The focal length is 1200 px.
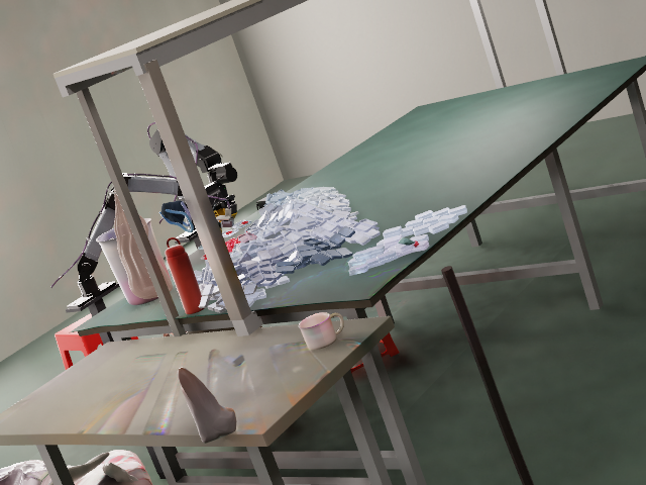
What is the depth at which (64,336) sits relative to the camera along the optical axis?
5206mm

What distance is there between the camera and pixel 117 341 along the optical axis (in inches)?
158.16

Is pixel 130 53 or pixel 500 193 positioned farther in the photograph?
pixel 500 193

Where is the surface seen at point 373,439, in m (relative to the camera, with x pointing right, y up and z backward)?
(0.144, -0.555, -3.387)

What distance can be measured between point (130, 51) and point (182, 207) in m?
0.467

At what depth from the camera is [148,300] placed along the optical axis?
4.032 metres

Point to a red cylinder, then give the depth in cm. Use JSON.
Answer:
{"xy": [182, 274], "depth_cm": 368.2}

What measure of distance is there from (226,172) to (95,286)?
646 millimetres

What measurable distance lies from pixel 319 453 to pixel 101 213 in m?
1.207

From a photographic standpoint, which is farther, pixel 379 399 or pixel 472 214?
pixel 472 214

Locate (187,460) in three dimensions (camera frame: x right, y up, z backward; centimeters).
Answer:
(-46.1, -73.9, -407.0)

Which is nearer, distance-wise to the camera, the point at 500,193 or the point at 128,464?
the point at 500,193

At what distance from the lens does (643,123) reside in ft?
16.964

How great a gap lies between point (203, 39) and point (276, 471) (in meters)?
1.292

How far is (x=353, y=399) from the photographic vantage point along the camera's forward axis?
10.941 feet

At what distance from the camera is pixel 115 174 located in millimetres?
3625

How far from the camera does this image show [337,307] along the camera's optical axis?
11.067 feet

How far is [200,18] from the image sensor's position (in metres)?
3.647
